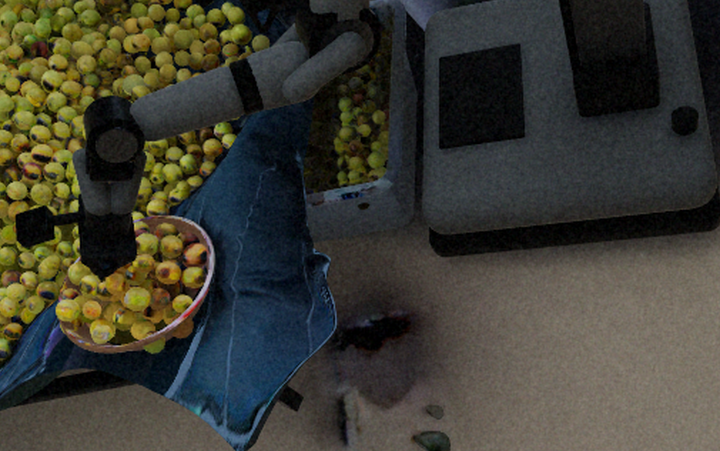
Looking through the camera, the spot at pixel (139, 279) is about 116 cm away.
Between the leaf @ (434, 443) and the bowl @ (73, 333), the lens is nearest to the bowl.
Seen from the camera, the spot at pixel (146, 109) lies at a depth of 94 cm.
